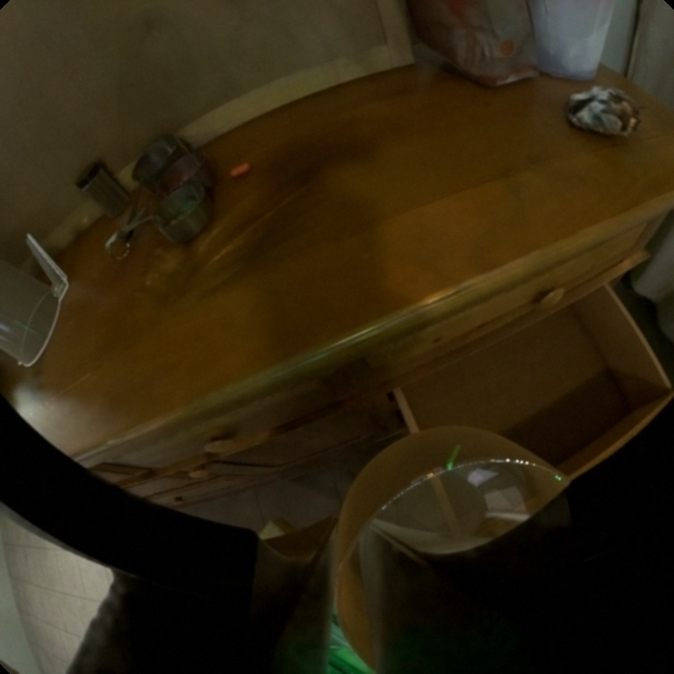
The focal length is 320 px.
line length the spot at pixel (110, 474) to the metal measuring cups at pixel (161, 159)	20.7 inches
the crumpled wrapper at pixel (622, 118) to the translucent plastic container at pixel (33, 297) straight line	29.6 inches
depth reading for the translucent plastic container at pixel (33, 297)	11.8 inches
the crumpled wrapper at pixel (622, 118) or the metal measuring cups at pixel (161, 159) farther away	the metal measuring cups
